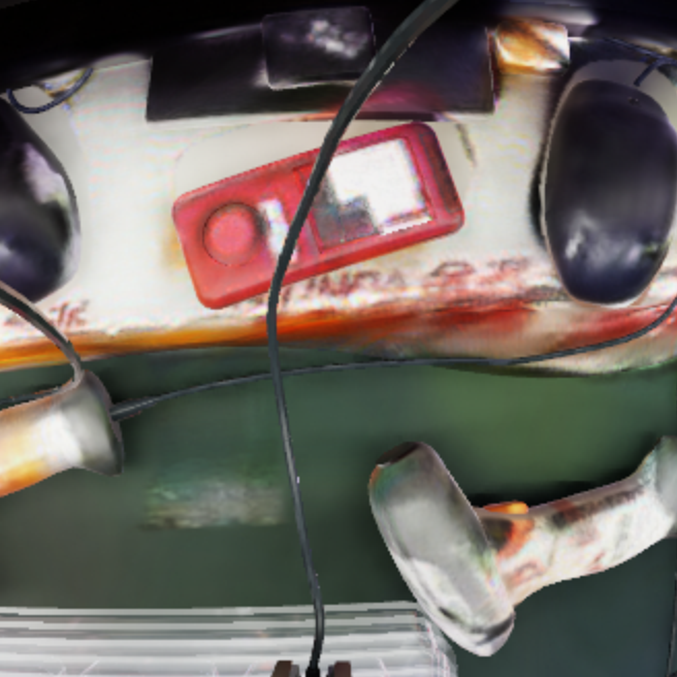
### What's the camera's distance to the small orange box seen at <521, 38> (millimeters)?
264 millimeters

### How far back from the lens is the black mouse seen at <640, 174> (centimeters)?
23.9 centimeters

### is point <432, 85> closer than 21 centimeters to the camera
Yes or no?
no

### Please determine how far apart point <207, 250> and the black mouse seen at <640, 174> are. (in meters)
0.173 meters

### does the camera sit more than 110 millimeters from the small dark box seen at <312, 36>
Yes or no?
yes

